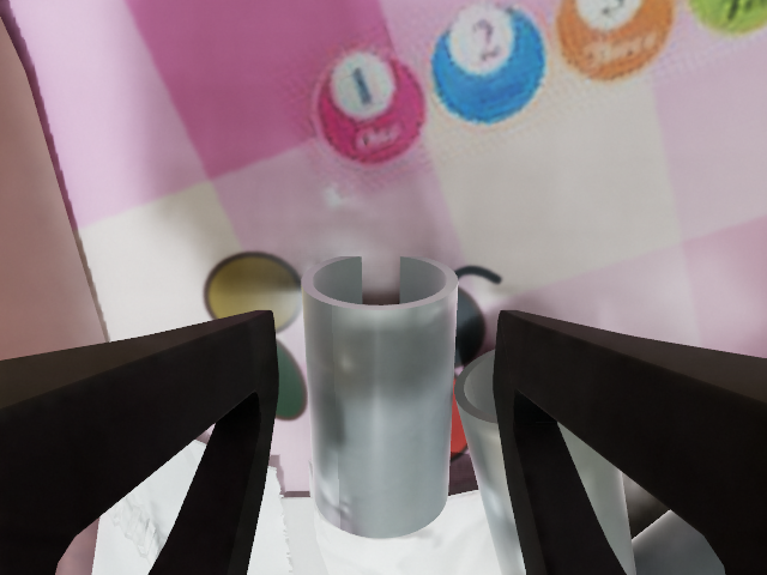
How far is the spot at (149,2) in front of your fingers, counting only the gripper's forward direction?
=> about 0.8 in
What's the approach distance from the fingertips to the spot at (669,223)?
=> about 0.7 in
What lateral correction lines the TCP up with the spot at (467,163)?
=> right by 0.6 in
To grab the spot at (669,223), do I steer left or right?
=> right
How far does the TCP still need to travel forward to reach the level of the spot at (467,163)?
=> about 0.8 in
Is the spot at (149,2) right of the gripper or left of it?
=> left
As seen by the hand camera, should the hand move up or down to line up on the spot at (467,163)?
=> up
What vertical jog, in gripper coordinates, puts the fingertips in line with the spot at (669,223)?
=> up by 0.6 in
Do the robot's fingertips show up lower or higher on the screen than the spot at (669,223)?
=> lower
